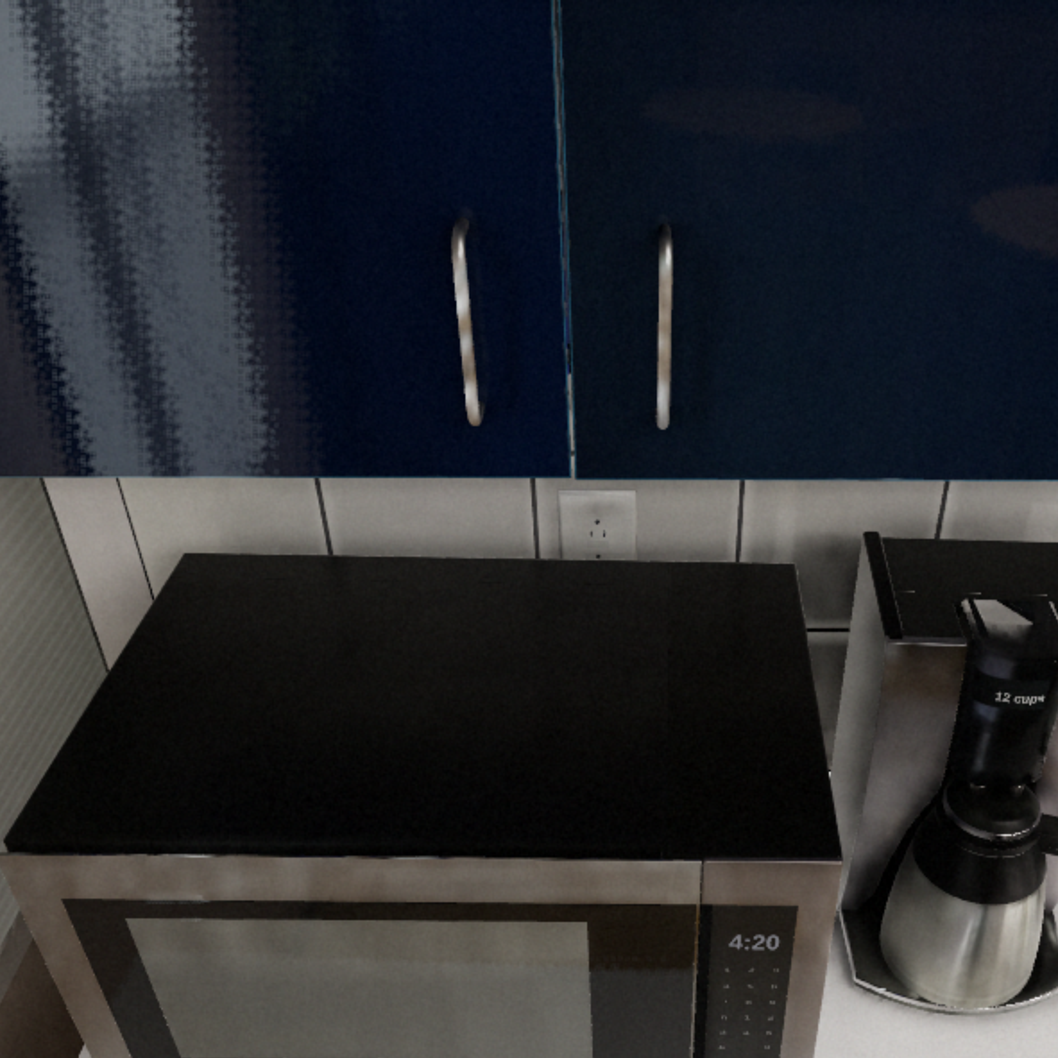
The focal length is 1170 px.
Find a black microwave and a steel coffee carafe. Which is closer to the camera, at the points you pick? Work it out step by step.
Black microwave: pixel (407, 937), depth ≈ 83.4 cm
Steel coffee carafe: pixel (992, 901), depth ≈ 101.2 cm
Compare the depths: 83.4 < 101.2
Answer: black microwave
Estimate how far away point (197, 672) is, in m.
0.94
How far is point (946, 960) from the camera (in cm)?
105.3
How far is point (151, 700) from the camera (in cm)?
91.0
